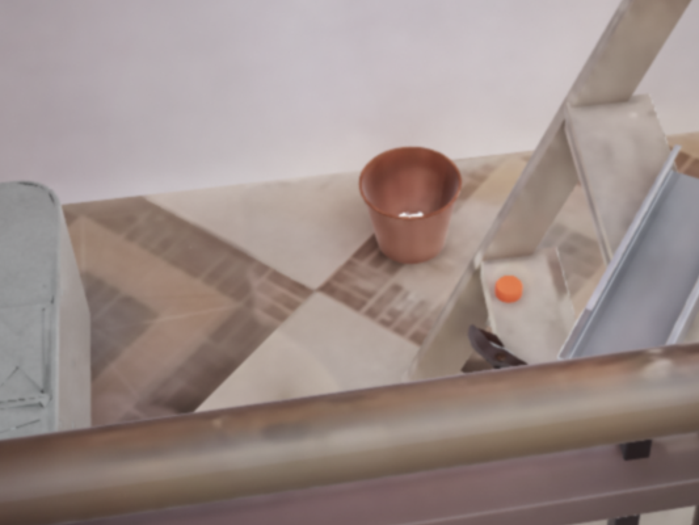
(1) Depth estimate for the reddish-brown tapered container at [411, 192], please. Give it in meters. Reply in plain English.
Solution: The camera's distance to the reddish-brown tapered container at [411, 192] comes out to 1.94 m.
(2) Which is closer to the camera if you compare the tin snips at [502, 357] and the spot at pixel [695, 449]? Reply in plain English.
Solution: Between the tin snips at [502, 357] and the spot at pixel [695, 449], the one that comes first in depth is the spot at pixel [695, 449].
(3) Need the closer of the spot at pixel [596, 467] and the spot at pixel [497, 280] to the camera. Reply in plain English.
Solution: In this photo, of the spot at pixel [596, 467] and the spot at pixel [497, 280], the one closer to the camera is the spot at pixel [596, 467].
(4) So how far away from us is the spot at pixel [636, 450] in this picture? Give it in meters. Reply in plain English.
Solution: Seen from the camera, the spot at pixel [636, 450] lies at a depth of 0.87 m.
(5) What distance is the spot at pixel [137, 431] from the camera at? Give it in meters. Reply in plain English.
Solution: The depth of the spot at pixel [137, 431] is 0.81 m.
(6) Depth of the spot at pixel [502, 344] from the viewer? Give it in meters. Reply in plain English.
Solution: The spot at pixel [502, 344] lies at roughly 1.52 m from the camera.
